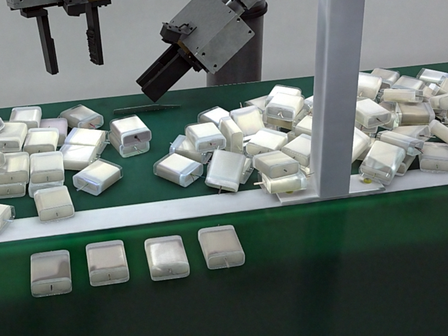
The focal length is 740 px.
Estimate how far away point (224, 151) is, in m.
0.936
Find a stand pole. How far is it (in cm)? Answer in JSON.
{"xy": [343, 75], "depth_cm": 83.3}
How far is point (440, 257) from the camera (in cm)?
81.4
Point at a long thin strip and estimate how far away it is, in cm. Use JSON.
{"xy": [149, 108], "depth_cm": 112.3}
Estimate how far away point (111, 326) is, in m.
0.729
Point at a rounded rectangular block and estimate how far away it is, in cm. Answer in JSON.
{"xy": [45, 274], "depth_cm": 77.2}
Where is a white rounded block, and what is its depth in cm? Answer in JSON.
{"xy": [218, 177], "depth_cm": 92.4}
